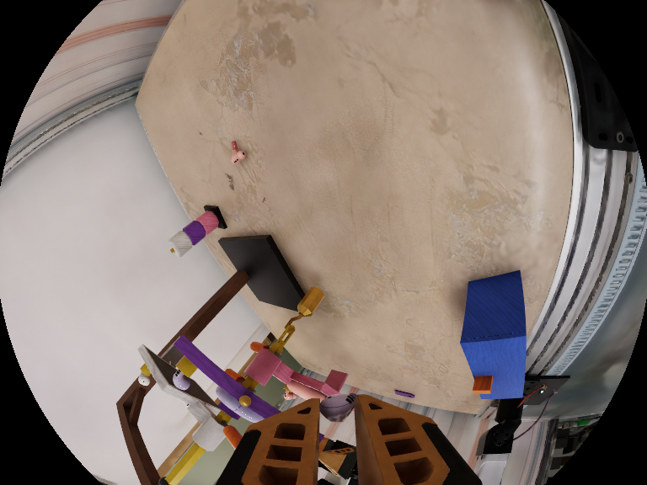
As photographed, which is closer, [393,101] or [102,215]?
[393,101]

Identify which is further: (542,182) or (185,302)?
(185,302)

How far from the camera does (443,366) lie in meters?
0.359

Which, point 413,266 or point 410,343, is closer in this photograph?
point 413,266

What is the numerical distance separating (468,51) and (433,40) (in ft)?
0.094

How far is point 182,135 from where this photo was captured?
33.1cm

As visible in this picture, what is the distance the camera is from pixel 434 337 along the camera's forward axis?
0.318m

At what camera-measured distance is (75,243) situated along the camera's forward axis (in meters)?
0.315

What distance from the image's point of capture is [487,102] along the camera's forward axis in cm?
11.9

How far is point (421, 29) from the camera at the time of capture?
0.107m

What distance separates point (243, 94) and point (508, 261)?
35.8cm

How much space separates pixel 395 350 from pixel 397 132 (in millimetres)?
396

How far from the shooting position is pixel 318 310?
449 mm

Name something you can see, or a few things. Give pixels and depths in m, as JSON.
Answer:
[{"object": "stand", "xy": [272, 268], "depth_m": 0.403}, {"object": "blue block", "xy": [499, 301], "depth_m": 0.173}, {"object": "purple earbud", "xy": [332, 405], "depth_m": 0.078}, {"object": "purple cylinder", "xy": [193, 231], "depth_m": 0.373}]

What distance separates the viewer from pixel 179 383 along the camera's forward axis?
5.34 inches

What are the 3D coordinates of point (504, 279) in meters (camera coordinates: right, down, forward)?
(0.195, 0.040, 0.188)

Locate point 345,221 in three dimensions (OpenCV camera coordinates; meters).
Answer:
(0.027, -0.025, 0.271)

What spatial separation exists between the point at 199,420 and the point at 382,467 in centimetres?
27.3
